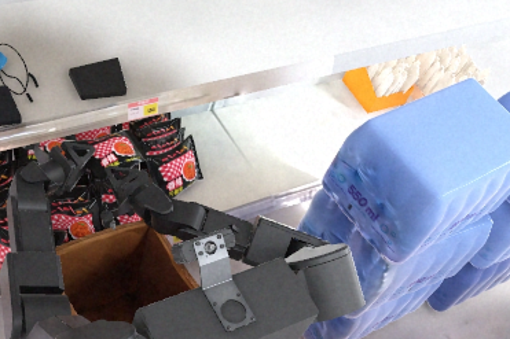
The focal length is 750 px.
The physical width of the water pack near (397, 187) comes out to 42 centimetres.
The water pack near (397, 187) is at a depth of 153 centimetres.
